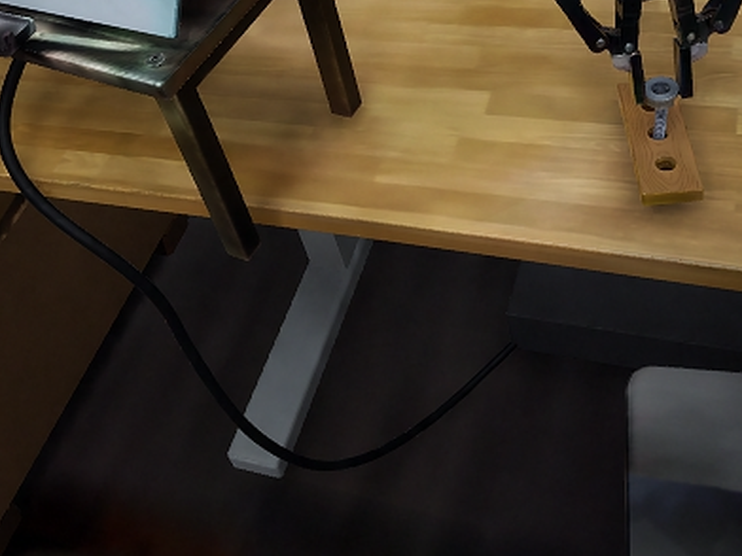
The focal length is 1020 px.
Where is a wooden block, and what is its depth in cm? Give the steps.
Pixel: (635, 121)
Endpoints: (630, 148), (688, 135)
Span in pixels = sqrt((688 - 630)^2 + (148 - 135)^2) = 59 px
Actual span ≈ 4.2 cm
Depth = focal length * actual span / span in pixels = 1020 * 4.2 / 59 = 72.6 cm
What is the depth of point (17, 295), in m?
1.415
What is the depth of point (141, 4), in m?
0.649
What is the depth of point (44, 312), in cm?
147.1
